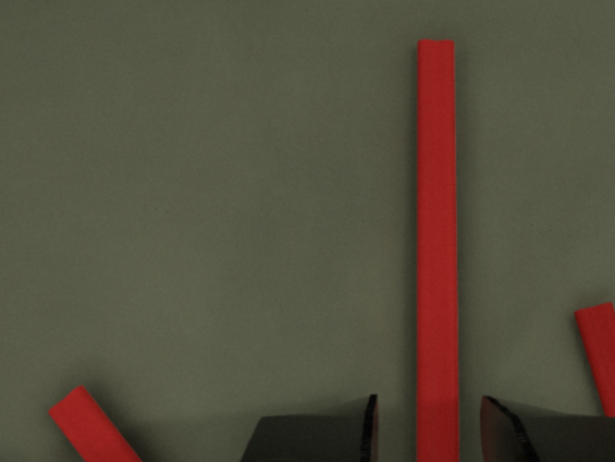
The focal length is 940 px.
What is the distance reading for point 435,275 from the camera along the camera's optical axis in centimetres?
15.1

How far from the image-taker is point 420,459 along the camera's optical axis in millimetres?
142

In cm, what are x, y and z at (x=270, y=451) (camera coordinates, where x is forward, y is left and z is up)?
(9.6, 0.4, -2.2)

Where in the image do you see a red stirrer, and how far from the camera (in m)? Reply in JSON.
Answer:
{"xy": [430, 326], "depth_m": 0.148}

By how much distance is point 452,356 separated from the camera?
14.6 cm

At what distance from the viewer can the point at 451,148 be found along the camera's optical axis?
0.513ft

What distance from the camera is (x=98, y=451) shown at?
0.15 meters

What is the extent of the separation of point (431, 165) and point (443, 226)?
0.01m

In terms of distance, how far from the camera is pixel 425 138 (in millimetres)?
157

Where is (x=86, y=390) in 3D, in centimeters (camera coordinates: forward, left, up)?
(15.1, 3.4, -2.5)

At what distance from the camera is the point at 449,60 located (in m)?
0.16

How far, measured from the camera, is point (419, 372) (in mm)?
146
